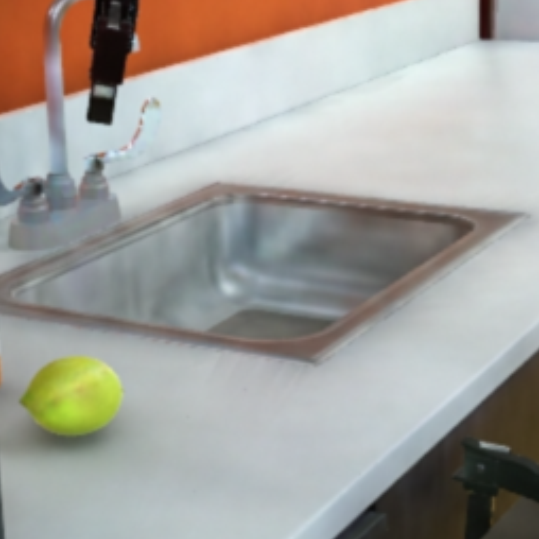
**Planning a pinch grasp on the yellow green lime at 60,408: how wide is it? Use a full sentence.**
The breadth of the yellow green lime at 60,408 is about 6 cm.

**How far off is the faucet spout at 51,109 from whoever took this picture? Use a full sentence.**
The z-distance from the camera to the faucet spout at 51,109 is 149 cm.

